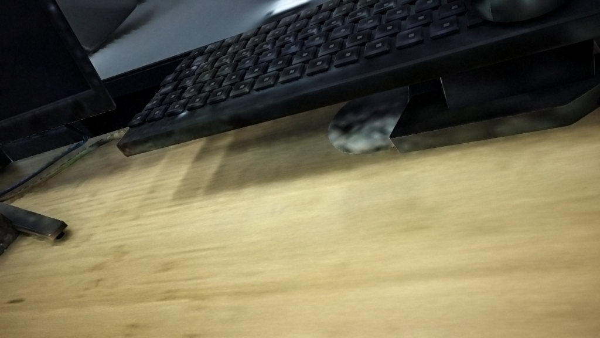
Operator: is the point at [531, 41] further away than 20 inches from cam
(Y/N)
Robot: N.
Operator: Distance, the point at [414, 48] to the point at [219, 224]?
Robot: 7 inches.
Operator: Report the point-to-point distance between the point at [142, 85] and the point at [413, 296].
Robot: 34 inches.
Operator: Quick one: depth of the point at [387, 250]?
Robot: 9 inches.
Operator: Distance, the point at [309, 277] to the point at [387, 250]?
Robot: 2 inches.
